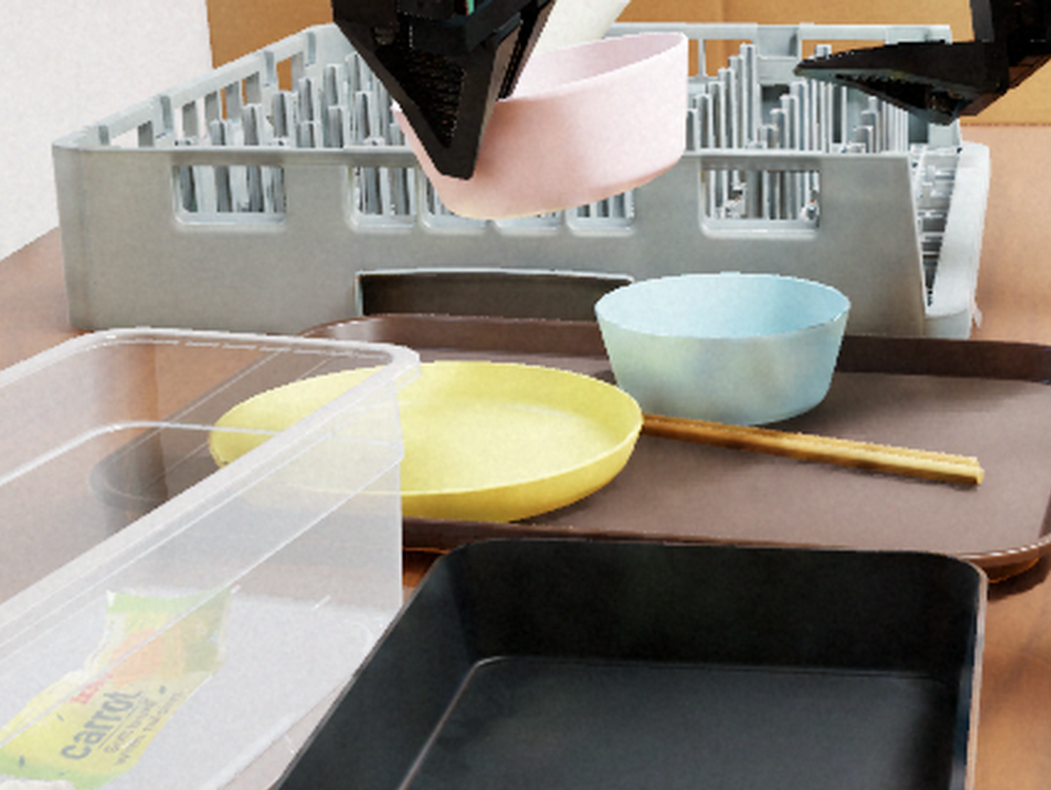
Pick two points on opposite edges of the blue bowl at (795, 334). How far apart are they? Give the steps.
True span ~ 10.7 cm
Edge pixels: (606, 350), (838, 350)
Span in pixels = 838 - 606 = 232 px
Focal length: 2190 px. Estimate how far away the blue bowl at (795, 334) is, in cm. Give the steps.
Distance = focal length * true span / span in pixels = 2190 * 10.7 / 232 = 101.0 cm
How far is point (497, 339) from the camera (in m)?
1.131
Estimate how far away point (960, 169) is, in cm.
149.3
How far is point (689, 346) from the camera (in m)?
0.977
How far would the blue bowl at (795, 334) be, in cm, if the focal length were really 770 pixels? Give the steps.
Distance = focal length * true span / span in pixels = 770 * 10.7 / 232 = 35.5 cm
